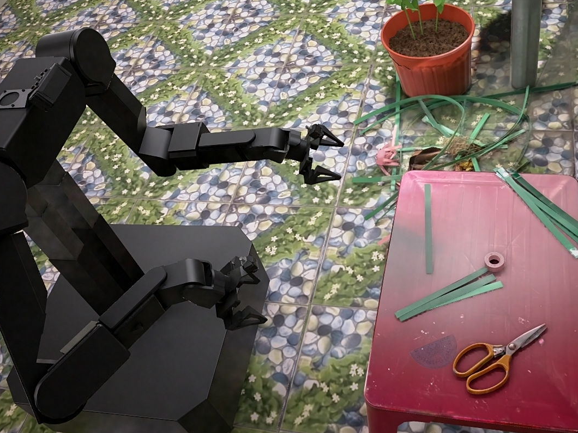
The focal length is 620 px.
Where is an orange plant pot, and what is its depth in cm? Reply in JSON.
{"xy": [441, 67], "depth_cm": 229.9}
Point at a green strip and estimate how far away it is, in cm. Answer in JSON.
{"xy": [444, 298], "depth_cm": 134.0}
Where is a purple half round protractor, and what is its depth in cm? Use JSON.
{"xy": [429, 354], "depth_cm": 126.5}
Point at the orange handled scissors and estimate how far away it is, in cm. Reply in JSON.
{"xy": [513, 347], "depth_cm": 123.1}
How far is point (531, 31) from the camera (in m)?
2.21
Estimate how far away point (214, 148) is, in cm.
155.3
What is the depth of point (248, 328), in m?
1.84
